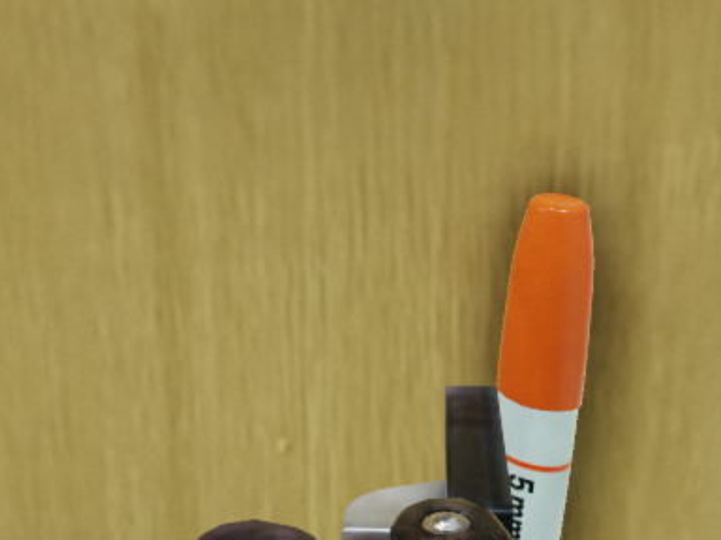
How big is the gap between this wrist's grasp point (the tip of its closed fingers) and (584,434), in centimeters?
13.4

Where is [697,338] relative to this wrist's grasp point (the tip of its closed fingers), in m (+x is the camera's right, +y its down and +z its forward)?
(0.044, -0.008, 0.121)

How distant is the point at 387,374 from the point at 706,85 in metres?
0.107

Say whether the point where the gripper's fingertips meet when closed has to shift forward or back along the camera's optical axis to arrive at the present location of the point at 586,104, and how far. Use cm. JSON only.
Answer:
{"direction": "forward", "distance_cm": 10.5}

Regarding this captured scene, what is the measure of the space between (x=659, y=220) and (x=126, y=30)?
0.137 meters

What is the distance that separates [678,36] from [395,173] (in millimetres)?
75

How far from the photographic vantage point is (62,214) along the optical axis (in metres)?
0.290

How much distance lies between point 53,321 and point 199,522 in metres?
0.068

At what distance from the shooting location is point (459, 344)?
293 mm

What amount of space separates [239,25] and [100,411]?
11.0cm

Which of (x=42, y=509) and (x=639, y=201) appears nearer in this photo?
(x=639, y=201)

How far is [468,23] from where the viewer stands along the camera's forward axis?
26.7cm

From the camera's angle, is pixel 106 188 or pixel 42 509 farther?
pixel 42 509

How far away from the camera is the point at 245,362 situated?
0.299 metres

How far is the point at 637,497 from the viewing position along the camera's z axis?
302 mm

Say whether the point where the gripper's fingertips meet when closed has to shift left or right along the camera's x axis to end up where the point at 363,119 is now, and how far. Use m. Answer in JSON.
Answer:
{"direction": "left", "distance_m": 0.041}

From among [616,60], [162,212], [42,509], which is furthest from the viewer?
[42,509]

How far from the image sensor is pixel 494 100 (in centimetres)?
27.2

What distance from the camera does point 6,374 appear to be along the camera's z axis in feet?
0.999

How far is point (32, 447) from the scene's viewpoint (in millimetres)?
311

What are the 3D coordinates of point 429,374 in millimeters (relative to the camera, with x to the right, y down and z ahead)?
(18, 27, 296)

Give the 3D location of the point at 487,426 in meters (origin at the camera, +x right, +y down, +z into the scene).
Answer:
(0.017, 0.020, 0.148)

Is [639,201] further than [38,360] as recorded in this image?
No

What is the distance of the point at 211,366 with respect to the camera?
0.983 feet

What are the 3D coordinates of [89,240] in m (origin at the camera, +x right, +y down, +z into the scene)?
(-0.069, -0.007, 0.291)

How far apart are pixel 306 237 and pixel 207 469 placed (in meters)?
0.072

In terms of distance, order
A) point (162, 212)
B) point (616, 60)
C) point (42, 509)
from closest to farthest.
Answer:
point (616, 60) → point (162, 212) → point (42, 509)
